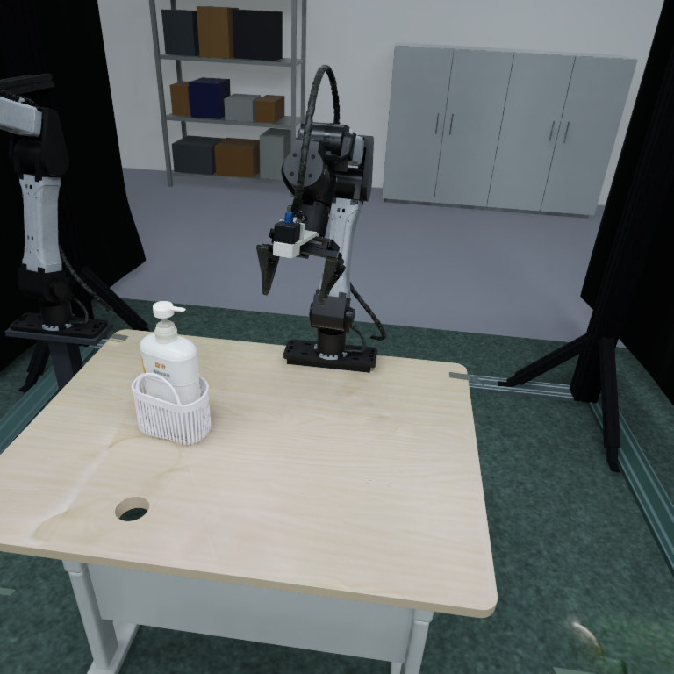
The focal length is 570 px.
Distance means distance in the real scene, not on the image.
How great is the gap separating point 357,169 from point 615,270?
1236 mm

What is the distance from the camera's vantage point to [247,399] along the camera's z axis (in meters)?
1.11

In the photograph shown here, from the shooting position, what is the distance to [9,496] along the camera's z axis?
0.88 metres

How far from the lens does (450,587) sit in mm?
771

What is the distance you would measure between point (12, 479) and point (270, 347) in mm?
565

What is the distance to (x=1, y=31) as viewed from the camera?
1.83 metres

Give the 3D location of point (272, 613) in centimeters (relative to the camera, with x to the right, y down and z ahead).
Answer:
(-12.5, 53.6, 110.8)

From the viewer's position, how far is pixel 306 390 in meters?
1.15

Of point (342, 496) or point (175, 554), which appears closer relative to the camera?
point (175, 554)

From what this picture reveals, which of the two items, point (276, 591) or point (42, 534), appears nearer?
point (42, 534)

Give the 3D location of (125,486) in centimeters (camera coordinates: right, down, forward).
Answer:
(-33.6, 23.7, 90.3)

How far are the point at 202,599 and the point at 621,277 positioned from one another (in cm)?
166.4

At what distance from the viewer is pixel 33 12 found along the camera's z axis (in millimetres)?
1855

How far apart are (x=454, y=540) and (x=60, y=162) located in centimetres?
101.9

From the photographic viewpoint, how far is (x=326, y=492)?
911 millimetres

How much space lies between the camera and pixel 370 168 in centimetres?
112.4

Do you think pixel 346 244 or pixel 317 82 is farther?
pixel 346 244

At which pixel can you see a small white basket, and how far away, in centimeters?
(147, 428), 102.2 centimeters
